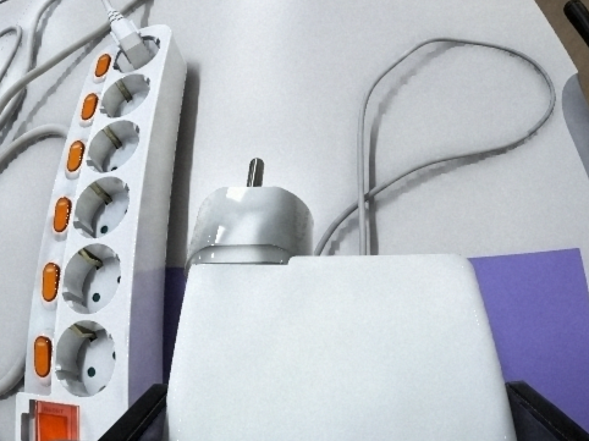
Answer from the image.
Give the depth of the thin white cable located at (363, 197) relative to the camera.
Its depth is about 22.0cm.
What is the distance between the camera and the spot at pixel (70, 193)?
It's about 23.4cm away.
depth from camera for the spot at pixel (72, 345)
Depth: 19.8cm.
